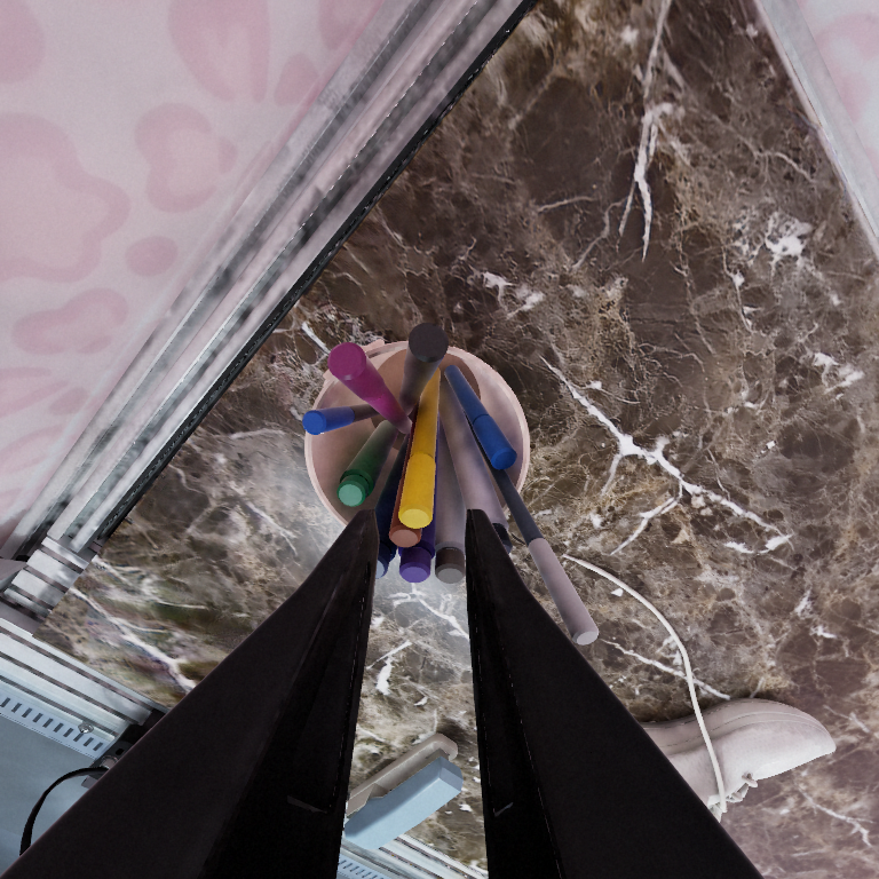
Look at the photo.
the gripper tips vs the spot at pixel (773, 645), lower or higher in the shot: Higher.
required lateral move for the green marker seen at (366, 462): Left.
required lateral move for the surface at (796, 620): Right.
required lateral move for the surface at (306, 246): Left.
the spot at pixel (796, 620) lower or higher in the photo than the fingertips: Lower.
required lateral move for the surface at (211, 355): Left.
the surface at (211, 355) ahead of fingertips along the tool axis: 176 mm.
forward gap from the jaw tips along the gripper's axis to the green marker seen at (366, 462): 55 mm.
